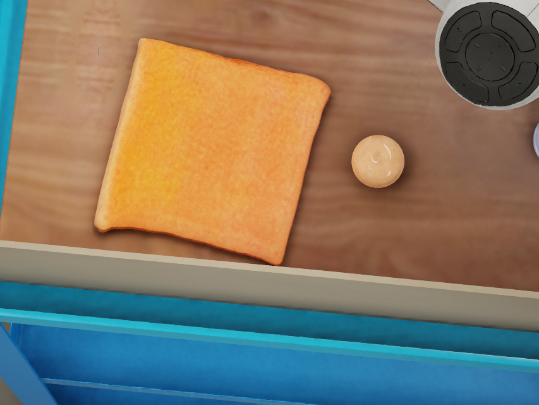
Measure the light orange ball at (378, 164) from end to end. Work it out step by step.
Real size ≈ 4.0 cm
Edge pixels: (378, 134), (378, 187)
Size in pixels = 187 − 134 = 53 px
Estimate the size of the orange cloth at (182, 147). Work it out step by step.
Real size ≈ 14.9 cm
Edge pixels: (115, 132), (303, 176)
Size in pixels = √((303 − 115)² + (176 − 132)²) = 193 px
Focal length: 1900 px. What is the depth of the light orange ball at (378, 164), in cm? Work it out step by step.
Distance = focal length × real size / size in pixels = 1900 × 4.0 / 53 = 143.4 cm
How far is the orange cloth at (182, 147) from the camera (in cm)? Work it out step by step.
Distance = focal length × real size / size in pixels = 1900 × 14.9 / 193 = 146.7 cm
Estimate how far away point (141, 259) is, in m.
1.284
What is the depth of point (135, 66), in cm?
148.3
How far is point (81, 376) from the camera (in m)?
1.855
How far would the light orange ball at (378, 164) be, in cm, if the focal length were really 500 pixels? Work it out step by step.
Distance = focal length × real size / size in pixels = 500 × 4.0 / 53 = 37.7 cm
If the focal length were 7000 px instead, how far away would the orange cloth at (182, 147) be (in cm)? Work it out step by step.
Distance = focal length × real size / size in pixels = 7000 × 14.9 / 193 = 540.4 cm
